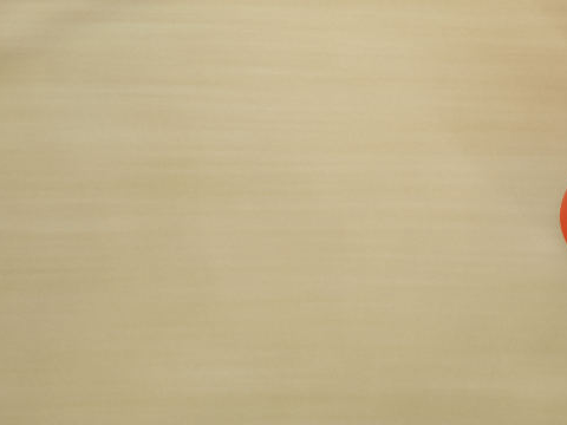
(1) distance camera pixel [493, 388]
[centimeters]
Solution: 35.6 centimeters.
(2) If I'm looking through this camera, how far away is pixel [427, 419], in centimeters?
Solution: 35.2 centimeters.
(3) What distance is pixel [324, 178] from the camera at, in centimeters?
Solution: 39.5 centimeters.
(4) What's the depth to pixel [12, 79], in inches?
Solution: 16.5 inches.
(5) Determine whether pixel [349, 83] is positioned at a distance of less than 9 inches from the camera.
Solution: No.
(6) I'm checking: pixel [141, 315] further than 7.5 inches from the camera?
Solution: Yes.
